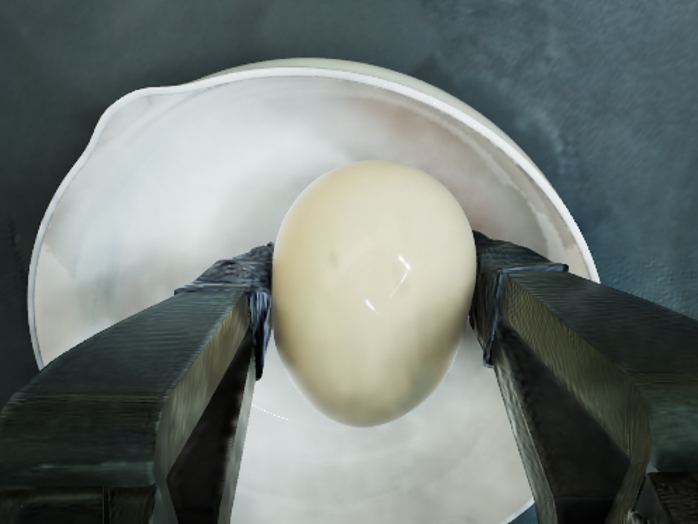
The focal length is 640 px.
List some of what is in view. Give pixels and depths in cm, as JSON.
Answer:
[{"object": "toy egg", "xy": [407, 236], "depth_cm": 11.0}]

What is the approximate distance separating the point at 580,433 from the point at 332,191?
0.061 meters

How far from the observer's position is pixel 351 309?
111mm

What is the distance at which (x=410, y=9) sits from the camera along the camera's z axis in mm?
142

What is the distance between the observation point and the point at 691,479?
7.5 centimetres

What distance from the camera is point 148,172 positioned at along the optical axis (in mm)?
140

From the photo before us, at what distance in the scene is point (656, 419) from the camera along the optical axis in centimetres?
7.4

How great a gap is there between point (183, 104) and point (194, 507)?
73mm

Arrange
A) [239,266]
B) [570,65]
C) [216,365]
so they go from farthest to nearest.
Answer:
1. [570,65]
2. [239,266]
3. [216,365]

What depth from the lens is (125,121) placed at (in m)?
0.112

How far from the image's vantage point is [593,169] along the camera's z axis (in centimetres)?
15.6

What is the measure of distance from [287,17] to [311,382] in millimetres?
80

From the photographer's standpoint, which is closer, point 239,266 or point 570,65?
point 239,266

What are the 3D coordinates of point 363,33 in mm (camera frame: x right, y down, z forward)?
(3, -51, 144)

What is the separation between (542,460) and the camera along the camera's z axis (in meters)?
0.109

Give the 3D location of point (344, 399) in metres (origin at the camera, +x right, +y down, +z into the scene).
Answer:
(-0.001, 0.026, 0.120)

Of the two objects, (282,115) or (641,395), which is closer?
(641,395)

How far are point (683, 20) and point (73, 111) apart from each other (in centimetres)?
14.0
